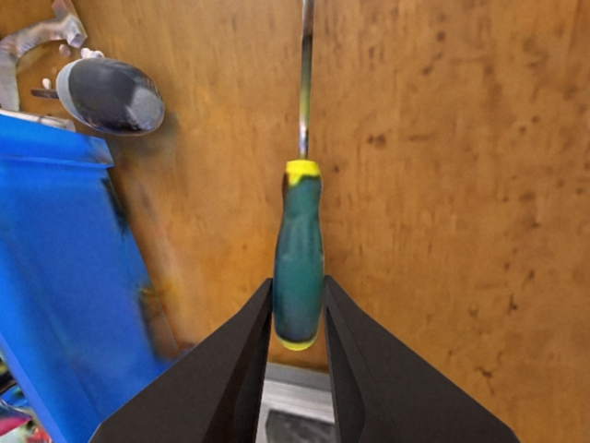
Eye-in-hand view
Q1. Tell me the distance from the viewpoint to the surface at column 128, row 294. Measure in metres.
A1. I'd estimate 0.161 m.

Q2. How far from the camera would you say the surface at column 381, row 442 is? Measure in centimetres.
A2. 4.1 cm, roughly.

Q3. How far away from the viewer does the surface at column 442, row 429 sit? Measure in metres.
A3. Depth: 0.035 m.

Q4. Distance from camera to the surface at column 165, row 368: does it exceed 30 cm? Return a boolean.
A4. false

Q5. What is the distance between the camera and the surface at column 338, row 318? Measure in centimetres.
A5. 7.4 cm.

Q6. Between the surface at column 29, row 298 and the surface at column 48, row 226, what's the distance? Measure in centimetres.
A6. approx 4.1 cm

